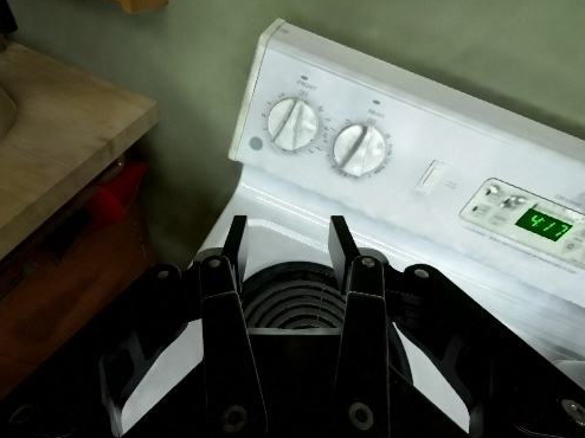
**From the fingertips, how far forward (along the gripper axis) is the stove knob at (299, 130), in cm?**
14.8 centimetres

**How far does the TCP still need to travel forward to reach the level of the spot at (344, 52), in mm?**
175 millimetres

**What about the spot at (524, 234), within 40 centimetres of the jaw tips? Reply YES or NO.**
YES

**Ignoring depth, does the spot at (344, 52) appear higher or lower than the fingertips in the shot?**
higher

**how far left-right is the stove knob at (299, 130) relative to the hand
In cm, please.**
right: 1.4 centimetres

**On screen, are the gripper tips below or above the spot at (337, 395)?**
above

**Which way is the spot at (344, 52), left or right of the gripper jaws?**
right

